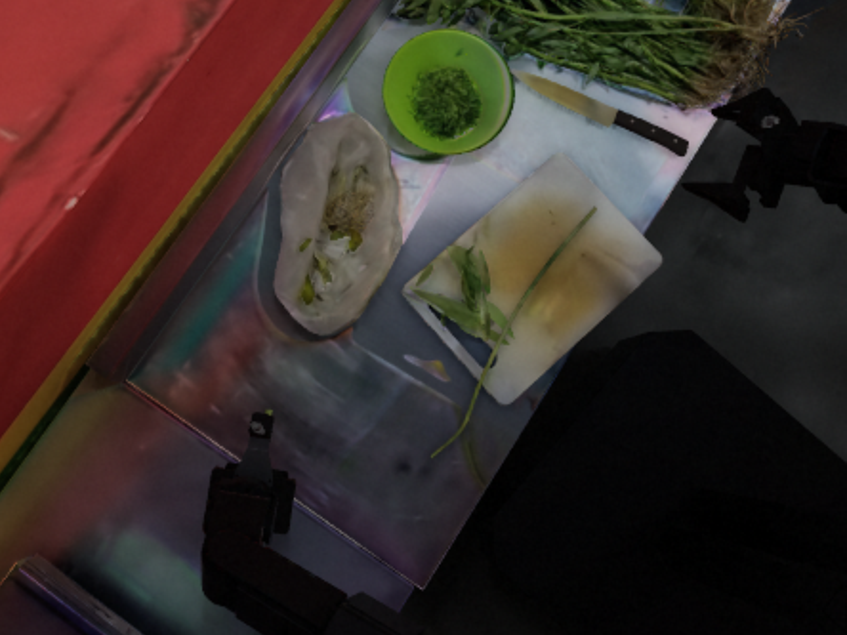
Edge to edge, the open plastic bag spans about 0.6ft.
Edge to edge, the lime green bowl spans 0.6ft.
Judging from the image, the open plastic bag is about 1.0ft long.
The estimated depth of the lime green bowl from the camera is 4.4ft.
